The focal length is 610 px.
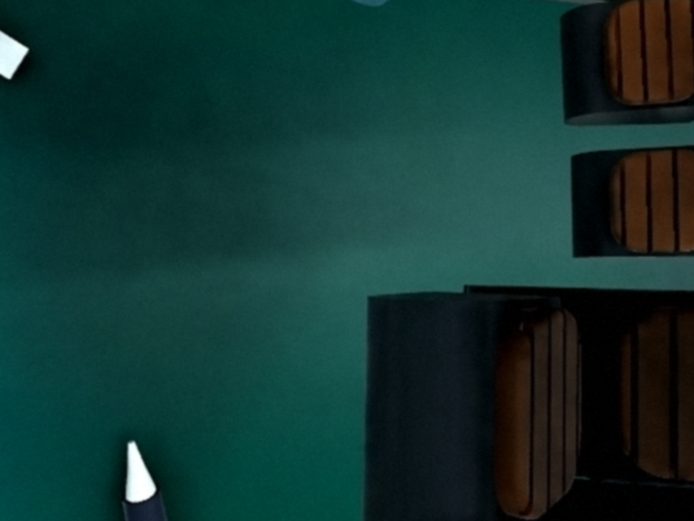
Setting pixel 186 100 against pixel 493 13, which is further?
pixel 493 13

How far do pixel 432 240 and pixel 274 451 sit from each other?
0.275ft

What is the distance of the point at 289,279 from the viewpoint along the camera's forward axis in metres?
0.179

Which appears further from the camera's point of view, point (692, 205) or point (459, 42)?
point (459, 42)

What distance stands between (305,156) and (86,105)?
59 mm

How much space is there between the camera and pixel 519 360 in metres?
0.049

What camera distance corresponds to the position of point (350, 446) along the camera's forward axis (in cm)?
20.2

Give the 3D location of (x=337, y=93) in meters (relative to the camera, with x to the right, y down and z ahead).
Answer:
(-0.003, -0.048, 0.173)

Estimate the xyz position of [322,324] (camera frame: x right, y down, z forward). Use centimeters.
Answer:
(-0.8, 2.0, 18.7)

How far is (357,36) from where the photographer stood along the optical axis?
6.79 inches

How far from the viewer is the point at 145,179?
0.509 ft

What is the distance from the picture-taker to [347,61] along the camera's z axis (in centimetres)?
17.3

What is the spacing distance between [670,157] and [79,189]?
0.130 meters

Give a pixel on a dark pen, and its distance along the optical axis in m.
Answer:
[144, 495], 0.163 m

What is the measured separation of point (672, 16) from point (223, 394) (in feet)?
0.471

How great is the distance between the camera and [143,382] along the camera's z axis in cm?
16.6

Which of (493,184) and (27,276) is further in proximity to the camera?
(493,184)

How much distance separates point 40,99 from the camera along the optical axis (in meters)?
0.141
